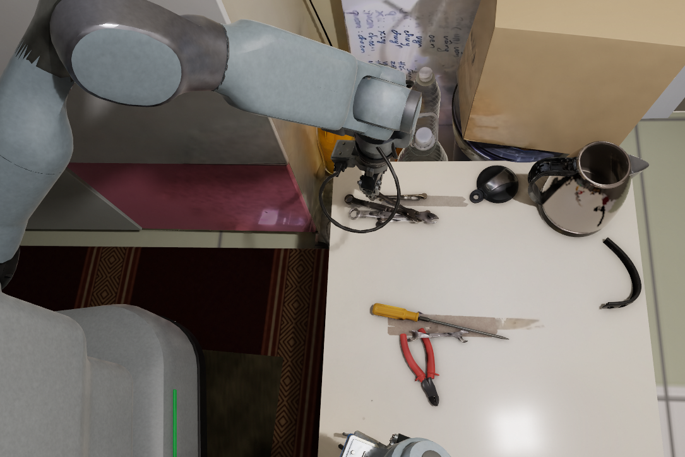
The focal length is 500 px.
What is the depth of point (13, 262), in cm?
62.6
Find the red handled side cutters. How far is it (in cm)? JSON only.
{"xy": [431, 364], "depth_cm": 96.9}
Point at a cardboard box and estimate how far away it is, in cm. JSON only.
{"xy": [571, 76], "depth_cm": 84.5}
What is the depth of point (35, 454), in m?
0.581
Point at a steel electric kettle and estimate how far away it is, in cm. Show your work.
Location: (579, 188)
Endpoints: (544, 158), (620, 209)
Size in the image = sqrt((620 - 544)**2 + (209 - 158)**2) = 92 px
True size ~ 17.7 cm
Depth = focal length * true size / size in the image = 500 * 17.7 / 92 = 96.2 cm
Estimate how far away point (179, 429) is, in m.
1.069
